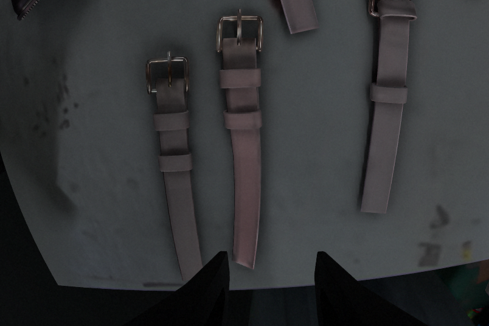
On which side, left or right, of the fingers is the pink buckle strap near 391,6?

right

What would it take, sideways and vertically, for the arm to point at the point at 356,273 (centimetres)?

7.2 right, 9.1 down

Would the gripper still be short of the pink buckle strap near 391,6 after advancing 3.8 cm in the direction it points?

yes

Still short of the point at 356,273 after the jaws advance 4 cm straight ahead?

yes

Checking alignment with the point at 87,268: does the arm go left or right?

left

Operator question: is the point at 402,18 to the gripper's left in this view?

no

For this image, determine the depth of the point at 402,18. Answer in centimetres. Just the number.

13.4

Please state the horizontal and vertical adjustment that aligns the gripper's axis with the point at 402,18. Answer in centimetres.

7.8 right, 10.6 up

